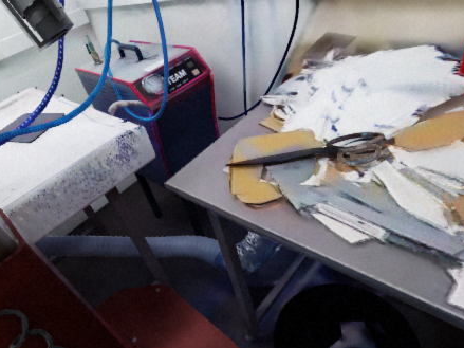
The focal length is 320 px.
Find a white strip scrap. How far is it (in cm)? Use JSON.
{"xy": [370, 227], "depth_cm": 48.2}
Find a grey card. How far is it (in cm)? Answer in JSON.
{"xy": [297, 187], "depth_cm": 58.2}
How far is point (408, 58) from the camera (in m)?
0.674
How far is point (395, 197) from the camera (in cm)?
50.0
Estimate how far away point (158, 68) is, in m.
0.984
